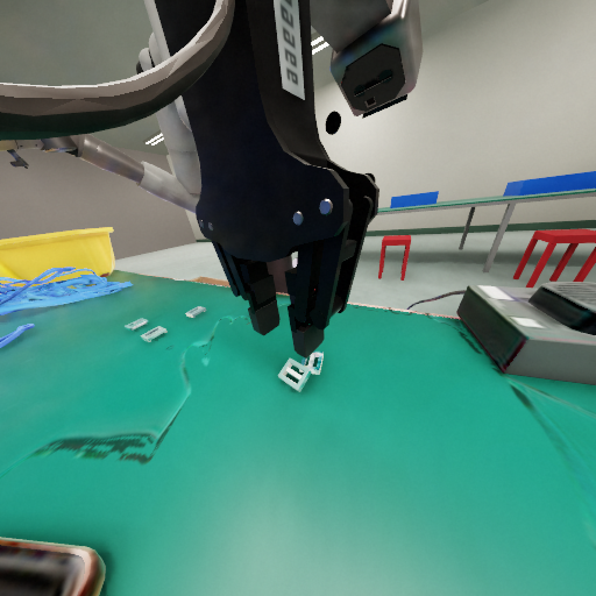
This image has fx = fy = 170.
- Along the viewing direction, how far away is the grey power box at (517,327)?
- 10.8 cm
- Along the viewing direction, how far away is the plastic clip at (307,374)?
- 12.1 cm
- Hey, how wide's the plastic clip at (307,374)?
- 2.0 cm
